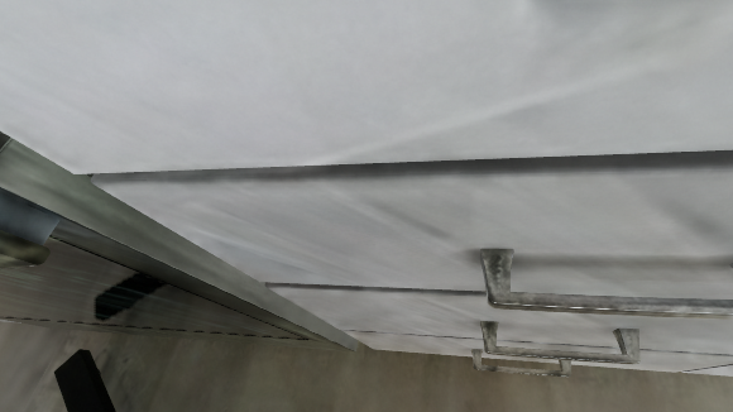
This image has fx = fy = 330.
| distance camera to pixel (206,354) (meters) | 0.87 |
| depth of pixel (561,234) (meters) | 0.15 |
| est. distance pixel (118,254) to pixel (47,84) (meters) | 0.16 |
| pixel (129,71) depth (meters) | 0.11 |
